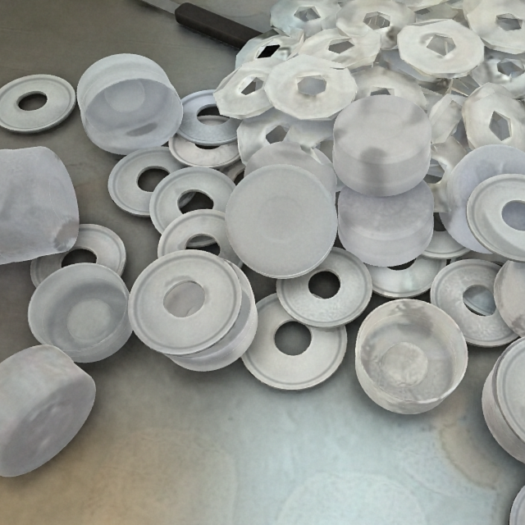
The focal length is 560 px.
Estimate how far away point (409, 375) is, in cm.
28.2
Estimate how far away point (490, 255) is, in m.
0.326
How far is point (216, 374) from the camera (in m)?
0.287
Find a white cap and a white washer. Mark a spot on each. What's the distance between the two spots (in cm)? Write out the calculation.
White cap: at (139, 89), depth ≈ 34.5 cm
White washer: at (216, 275), depth ≈ 27.8 cm
Gap across the image ≈ 12.8 cm
Depth gap = 34.5 − 27.8 = 6.7 cm
Distance = √(gap across the image² + depth gap²) = √(12.8² + 6.7²) = 14.4 cm
